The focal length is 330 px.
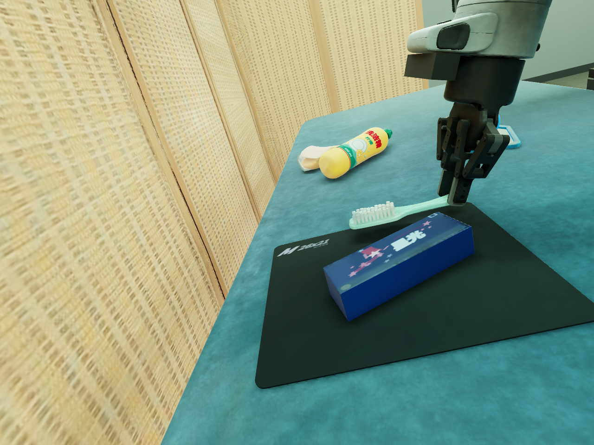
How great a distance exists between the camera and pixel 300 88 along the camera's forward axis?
1.562 metres

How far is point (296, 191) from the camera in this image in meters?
0.710

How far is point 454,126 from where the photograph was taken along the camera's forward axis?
16.46 inches

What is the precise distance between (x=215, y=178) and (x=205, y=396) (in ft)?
1.874

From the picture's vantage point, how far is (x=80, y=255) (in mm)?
376

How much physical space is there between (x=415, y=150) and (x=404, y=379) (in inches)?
22.74

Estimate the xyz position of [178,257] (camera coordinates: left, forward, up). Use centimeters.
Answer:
(20.0, 56.3, -5.8)

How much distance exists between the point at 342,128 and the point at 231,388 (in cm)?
96.6

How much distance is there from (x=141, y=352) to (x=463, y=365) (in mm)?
386

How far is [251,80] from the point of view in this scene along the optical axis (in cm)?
134.1

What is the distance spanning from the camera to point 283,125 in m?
1.511

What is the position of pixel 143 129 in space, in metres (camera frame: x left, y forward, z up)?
(0.244, 0.531, 0.149)

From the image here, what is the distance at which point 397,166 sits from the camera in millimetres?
686

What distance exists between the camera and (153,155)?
1.792 feet

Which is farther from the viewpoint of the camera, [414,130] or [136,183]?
[414,130]

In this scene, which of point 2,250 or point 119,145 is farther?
point 119,145

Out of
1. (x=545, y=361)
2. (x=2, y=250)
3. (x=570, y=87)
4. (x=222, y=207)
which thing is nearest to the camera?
(x=545, y=361)
